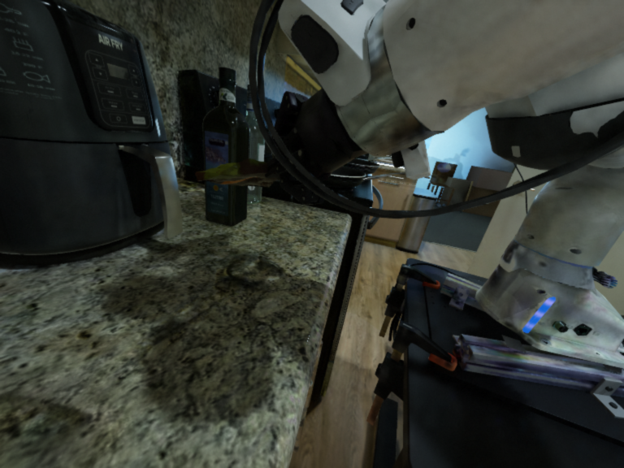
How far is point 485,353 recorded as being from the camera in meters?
0.38

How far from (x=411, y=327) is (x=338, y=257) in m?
0.18

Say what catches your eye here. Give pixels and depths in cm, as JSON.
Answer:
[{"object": "dark green oil bottle", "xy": [218, 136], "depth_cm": 47.0}]

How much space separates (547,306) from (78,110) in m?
0.71

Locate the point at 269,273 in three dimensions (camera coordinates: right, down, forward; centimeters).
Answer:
(-7.0, 6.5, 39.5)

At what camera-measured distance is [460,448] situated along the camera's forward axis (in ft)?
1.00

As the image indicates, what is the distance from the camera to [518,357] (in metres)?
0.39

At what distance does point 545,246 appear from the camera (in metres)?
0.38

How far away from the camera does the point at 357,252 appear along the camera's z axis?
2.632 ft

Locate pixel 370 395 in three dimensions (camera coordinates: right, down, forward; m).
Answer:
(0.286, 0.794, 1.184)

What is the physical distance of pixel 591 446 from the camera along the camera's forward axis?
32.8 cm

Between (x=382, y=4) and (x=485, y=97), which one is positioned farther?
(x=382, y=4)

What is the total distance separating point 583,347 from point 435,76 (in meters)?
0.53

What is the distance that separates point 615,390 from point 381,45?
2.039 ft

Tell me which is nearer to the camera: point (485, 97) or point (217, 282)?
point (485, 97)

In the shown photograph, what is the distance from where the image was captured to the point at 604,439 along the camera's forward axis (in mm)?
337

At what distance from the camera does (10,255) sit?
31.6cm
